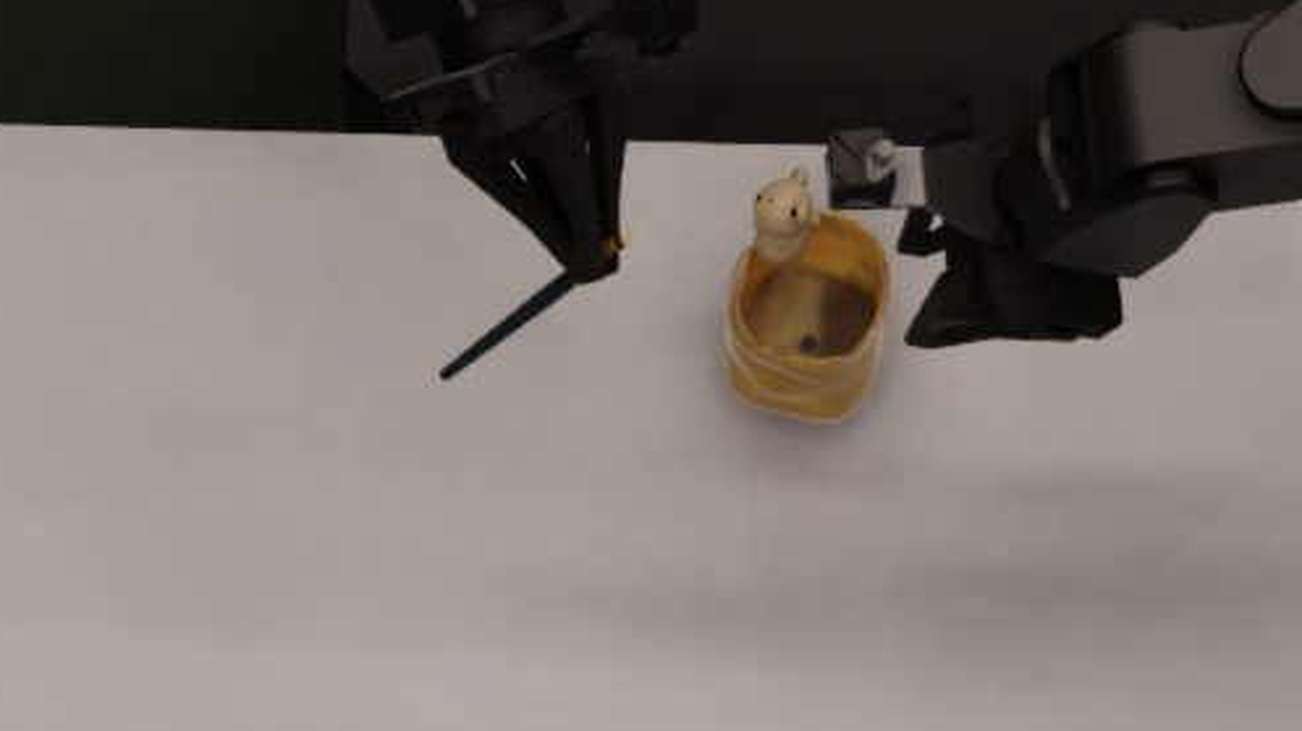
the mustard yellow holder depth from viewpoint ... 2.4 m
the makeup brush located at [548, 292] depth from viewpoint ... 2.2 m
